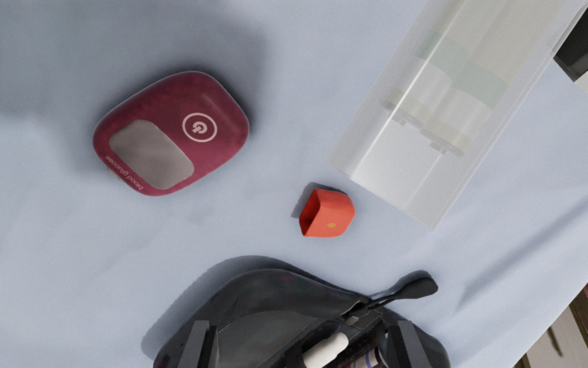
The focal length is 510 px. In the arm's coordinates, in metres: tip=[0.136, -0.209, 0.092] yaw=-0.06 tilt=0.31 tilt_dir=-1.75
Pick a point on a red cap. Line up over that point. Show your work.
Red cap: at (334, 217)
Where the gripper would land: (310, 110)
Gap right in the image ≈ 0.015 m
Gap up in the image ≈ -0.057 m
Image right, in the arm's axes = (cos(yaw), sin(yaw)) = (cos(-0.06), sin(-0.06)) = (0.998, -0.060)
Image up, in the arm's axes = (-sin(yaw), cos(yaw)) = (0.060, 0.998)
Move = gap right · image right + gap up · image up = 0.015 · (0.998, -0.060) + (-0.057) · (0.060, 0.998) = (0.012, -0.058) m
New position = tip + move = (0.136, -0.209) + (0.012, -0.058) = (0.148, -0.267) m
Distance to move = √(0.012² + (-0.058)²) = 0.059 m
Lined up before the move (within 0.02 m)? 0.059 ≥ 0.02, so no
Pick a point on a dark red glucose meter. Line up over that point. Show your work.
Dark red glucose meter: at (180, 145)
Where the gripper would land: (310, 110)
Gap right in the image ≈ -0.063 m
Gap up in the image ≈ -0.011 m
Image right, in the arm's axes = (cos(yaw), sin(yaw)) = (cos(-0.06), sin(-0.06)) = (0.998, -0.060)
Image up, in the arm's axes = (-sin(yaw), cos(yaw)) = (0.060, 0.998)
Move = gap right · image right + gap up · image up = -0.063 · (0.998, -0.060) + (-0.011) · (0.060, 0.998) = (-0.064, -0.007) m
New position = tip + move = (0.136, -0.209) + (-0.064, -0.007) = (0.072, -0.216) m
Distance to move = √((-0.064)² + (-0.007)²) = 0.064 m
Lined up before the move (within 0.02 m)? 0.064 ≥ 0.02, so no
